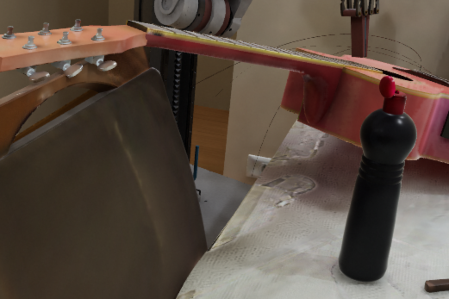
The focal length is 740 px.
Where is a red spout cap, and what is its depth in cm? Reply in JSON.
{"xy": [395, 96], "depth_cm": 86.6}
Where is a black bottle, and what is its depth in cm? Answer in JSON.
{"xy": [372, 209], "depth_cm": 91.2}
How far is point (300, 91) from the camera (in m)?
1.25
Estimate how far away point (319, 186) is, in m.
1.23
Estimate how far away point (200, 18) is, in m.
1.10
